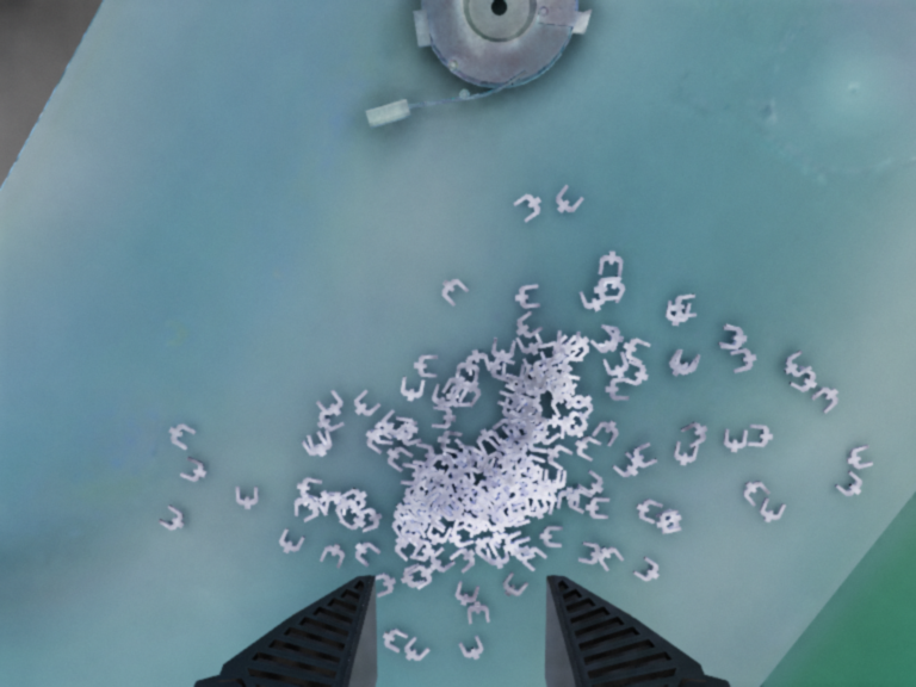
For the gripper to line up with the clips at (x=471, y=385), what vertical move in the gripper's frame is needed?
5.1 cm up

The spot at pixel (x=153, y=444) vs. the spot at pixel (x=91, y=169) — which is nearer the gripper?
the spot at pixel (x=153, y=444)

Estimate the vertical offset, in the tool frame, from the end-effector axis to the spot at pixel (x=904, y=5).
15.7 cm up

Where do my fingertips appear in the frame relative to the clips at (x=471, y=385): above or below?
below

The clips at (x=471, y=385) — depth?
~22.4 cm

